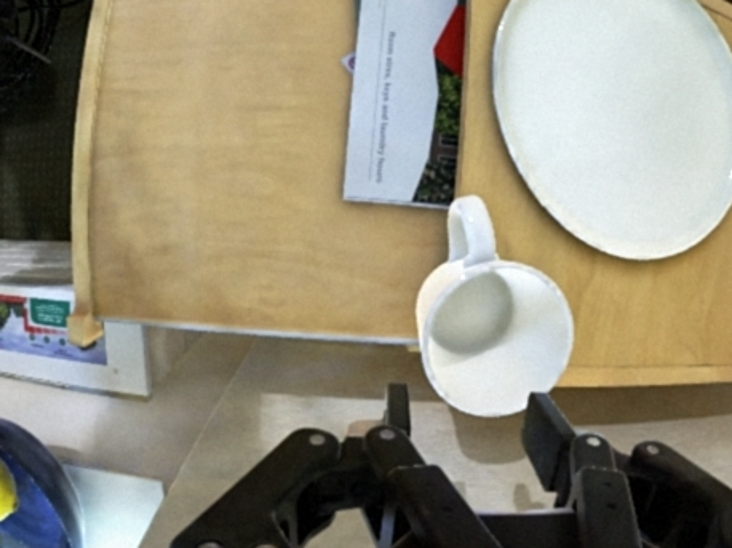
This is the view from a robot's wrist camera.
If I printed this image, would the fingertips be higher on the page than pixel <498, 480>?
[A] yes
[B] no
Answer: [A]
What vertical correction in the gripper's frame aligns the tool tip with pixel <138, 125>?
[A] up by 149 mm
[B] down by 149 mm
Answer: [A]
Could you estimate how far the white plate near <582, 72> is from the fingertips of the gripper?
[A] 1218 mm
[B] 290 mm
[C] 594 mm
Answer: [B]
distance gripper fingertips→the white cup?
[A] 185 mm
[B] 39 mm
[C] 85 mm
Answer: [A]
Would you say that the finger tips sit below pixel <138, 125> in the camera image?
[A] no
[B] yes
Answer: [B]
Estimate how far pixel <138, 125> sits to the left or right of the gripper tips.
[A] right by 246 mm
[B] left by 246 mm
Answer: [B]
